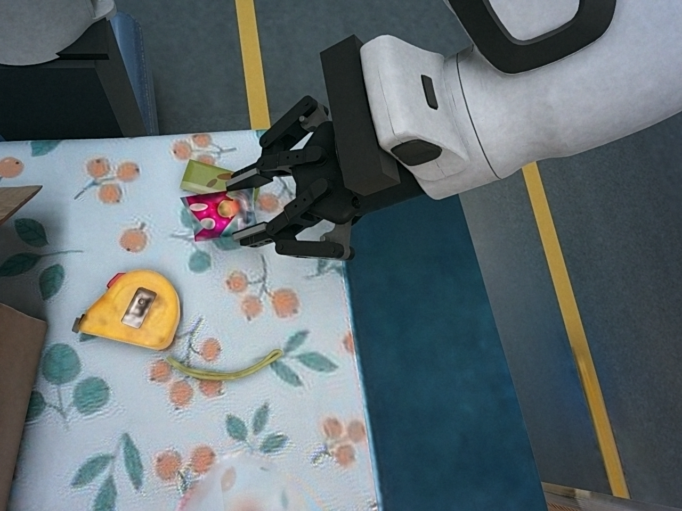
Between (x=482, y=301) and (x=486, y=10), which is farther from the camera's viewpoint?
(x=482, y=301)

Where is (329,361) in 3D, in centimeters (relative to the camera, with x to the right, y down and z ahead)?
(-1.2, 10.4, 48.7)

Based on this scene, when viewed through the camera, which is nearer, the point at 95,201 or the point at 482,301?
the point at 95,201

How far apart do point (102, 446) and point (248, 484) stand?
13.0cm

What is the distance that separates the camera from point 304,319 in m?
0.493

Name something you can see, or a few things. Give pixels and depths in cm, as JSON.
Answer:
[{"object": "small candy packet", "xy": [207, 208], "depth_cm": 42.3}, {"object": "yellow tape measure", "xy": [149, 311], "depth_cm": 43.3}]

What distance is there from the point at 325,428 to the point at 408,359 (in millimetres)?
108

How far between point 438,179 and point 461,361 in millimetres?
262

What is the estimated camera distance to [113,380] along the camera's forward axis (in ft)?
1.456

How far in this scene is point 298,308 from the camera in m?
0.495

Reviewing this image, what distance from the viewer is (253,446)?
452mm

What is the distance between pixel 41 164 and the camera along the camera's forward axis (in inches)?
19.04

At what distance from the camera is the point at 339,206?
0.367m

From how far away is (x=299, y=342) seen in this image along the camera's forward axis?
48.6 cm

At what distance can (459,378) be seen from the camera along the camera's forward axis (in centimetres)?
51.0

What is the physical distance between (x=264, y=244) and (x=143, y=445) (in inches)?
8.16

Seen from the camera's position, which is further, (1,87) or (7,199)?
(1,87)

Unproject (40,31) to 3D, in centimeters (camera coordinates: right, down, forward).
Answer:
(-29.6, -22.1, 48.7)
